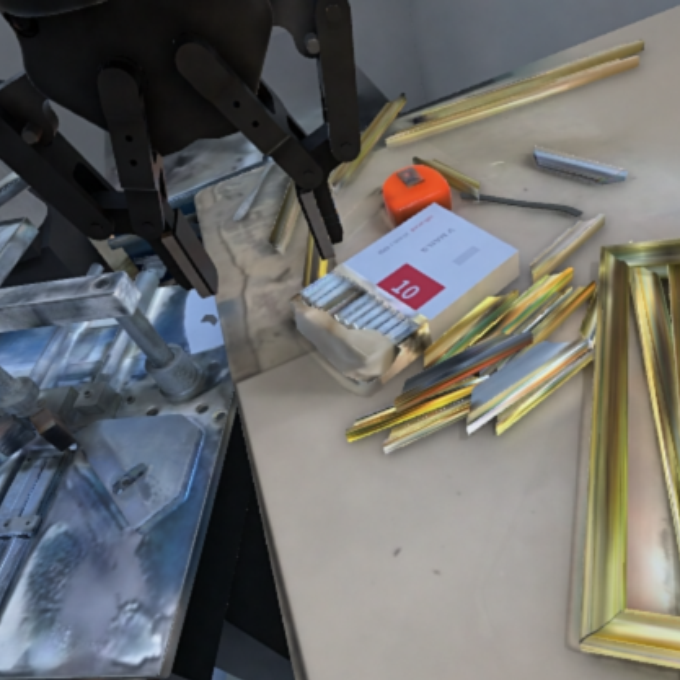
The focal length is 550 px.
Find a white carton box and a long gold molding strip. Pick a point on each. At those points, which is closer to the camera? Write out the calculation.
White carton box: at (429, 292), depth ≈ 48.4 cm
Long gold molding strip: at (514, 100), depth ≈ 71.7 cm
Depths: 48.4 < 71.7
Answer: white carton box
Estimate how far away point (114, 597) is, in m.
0.425
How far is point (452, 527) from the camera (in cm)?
37.6
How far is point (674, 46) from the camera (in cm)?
75.2
